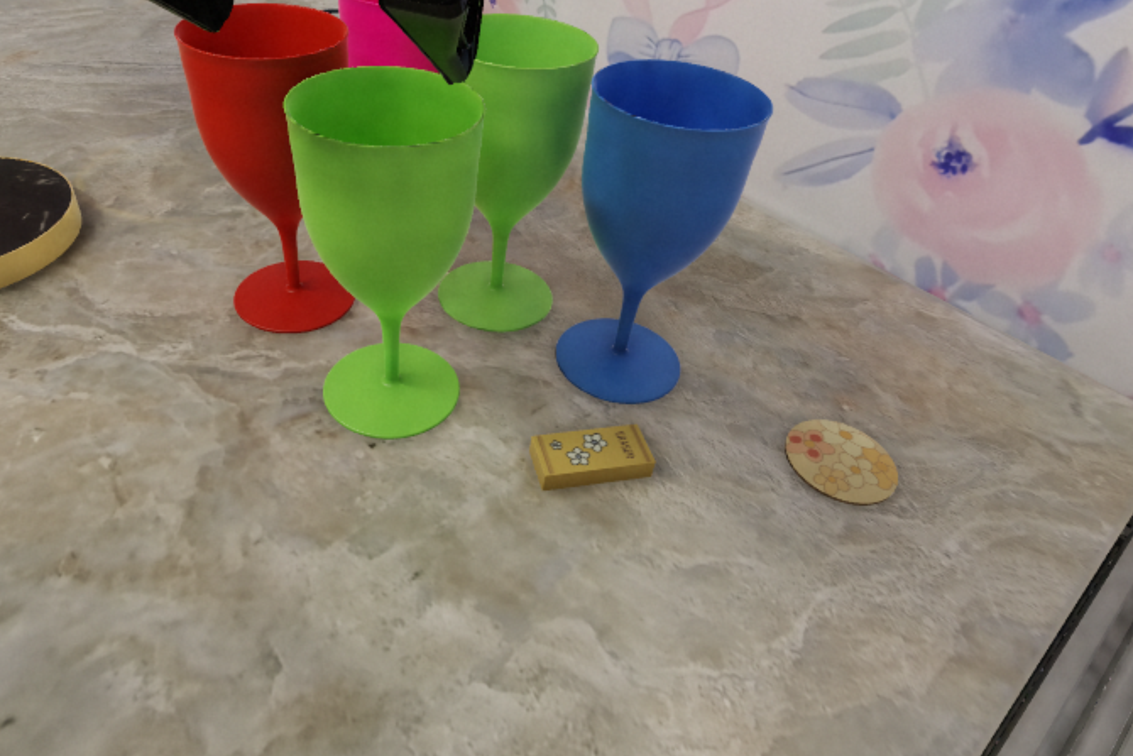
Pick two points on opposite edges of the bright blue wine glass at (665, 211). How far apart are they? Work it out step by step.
Physical size ≈ 18.3 cm
Opposite edges: (640, 404), (686, 62)
Size in pixels = √((686 - 640)² + (404 - 62)²) = 345 px
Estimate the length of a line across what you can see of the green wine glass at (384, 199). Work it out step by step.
Physical size ≈ 18.4 cm
Opposite edges: (384, 65), (384, 439)
Size in pixels = 439 - 65 = 374 px
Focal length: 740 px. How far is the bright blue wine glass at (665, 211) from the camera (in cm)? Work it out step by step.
Depth = focal length × physical size / size in pixels = 740 × 18.3 / 345 = 39.3 cm
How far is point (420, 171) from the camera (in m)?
0.287
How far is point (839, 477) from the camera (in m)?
0.379
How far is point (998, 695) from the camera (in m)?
0.302
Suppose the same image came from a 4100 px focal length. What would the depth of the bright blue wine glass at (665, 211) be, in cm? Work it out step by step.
Depth = focal length × physical size / size in pixels = 4100 × 18.3 / 345 = 217.5 cm
